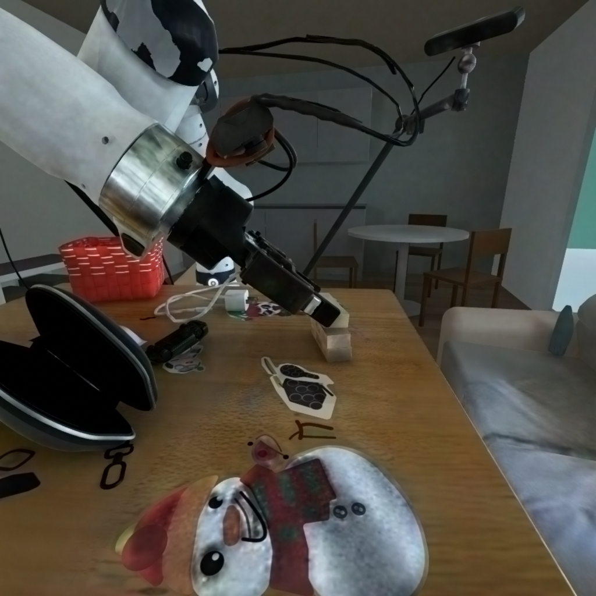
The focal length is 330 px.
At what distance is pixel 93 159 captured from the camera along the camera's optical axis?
9.67 inches

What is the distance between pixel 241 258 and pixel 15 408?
0.18 m

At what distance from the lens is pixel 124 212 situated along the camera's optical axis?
0.27 meters

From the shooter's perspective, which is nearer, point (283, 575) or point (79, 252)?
point (283, 575)

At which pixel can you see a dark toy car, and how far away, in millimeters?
(197, 328), 358 millimeters

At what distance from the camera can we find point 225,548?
0.534 ft

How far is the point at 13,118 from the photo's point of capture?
22.9 centimetres

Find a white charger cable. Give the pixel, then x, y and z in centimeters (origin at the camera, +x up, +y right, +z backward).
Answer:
[168,313], at (-2.0, -16.9, -43.7)

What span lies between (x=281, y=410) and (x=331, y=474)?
0.230ft

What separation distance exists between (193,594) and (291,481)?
0.07m

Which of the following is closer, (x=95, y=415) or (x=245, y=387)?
(x=95, y=415)

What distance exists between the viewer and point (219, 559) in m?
0.16

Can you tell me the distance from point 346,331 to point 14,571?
271 mm

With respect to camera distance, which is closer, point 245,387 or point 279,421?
point 279,421

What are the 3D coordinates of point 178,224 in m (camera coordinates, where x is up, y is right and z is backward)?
(0.061, -0.098, -0.276)

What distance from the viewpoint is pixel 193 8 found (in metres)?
0.28

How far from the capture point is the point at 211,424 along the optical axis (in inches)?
9.81

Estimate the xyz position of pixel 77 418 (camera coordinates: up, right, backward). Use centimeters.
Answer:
(-8.2, -15.1, -22.9)

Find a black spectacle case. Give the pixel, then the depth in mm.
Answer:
(58, 416), 233 mm

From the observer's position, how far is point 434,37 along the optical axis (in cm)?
66.9

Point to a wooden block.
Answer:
[332,357]
